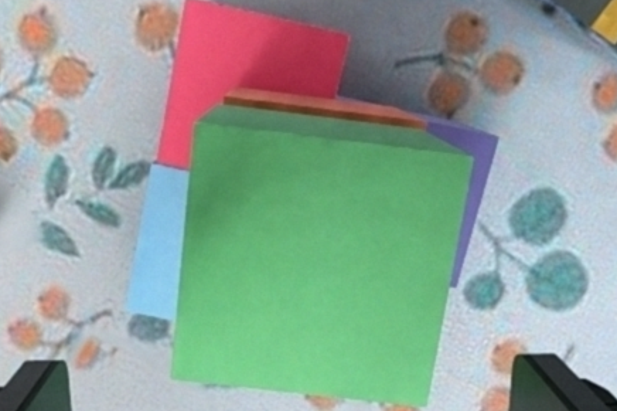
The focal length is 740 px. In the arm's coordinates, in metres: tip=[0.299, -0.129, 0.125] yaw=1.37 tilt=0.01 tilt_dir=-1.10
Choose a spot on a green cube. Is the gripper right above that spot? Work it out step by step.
Green cube: pixel (263, 299)
Spot straight below the gripper: (286, 309)
Error right in the picture ≈ -0.006 m
Error up in the picture ≈ 0.003 m
Picture right, in the arm's axes = (cos(yaw), sin(yaw)) = (cos(1.37), sin(1.37)) = (0.199, 0.980)
Picture up, in the arm's axes = (-sin(yaw), cos(yaw)) = (-0.980, 0.199)
Move = error right · picture right + error up · picture up = -0.006 · (0.199, 0.980) + 0.003 · (-0.980, 0.199) = (-0.004, -0.005) m
New position = tip + move = (0.299, -0.129) + (-0.004, -0.005) = (0.295, -0.134) m
Length of the move = √((-0.004)² + (-0.005)²) = 0.006 m
Lined up (within 0.02 m)? 0.006 < 0.02, so yes
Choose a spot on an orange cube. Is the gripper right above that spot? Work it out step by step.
Orange cube: pixel (375, 115)
Spot straight below the gripper: (286, 309)
Error right in the picture ≈ 0.032 m
Error up in the picture ≈ 0.045 m
Picture right, in the arm's axes = (cos(yaw), sin(yaw)) = (cos(1.37), sin(1.37)) = (0.199, 0.980)
Picture up, in the arm's axes = (-sin(yaw), cos(yaw)) = (-0.980, 0.199)
Move = error right · picture right + error up · picture up = 0.032 · (0.199, 0.980) + 0.045 · (-0.980, 0.199) = (-0.038, 0.040) m
New position = tip + move = (0.299, -0.129) + (-0.038, 0.040) = (0.261, -0.089) m
Length of the move = √((-0.038)² + 0.040²) = 0.055 m
Lined up (within 0.02 m)? 0.055 ≥ 0.02, so no
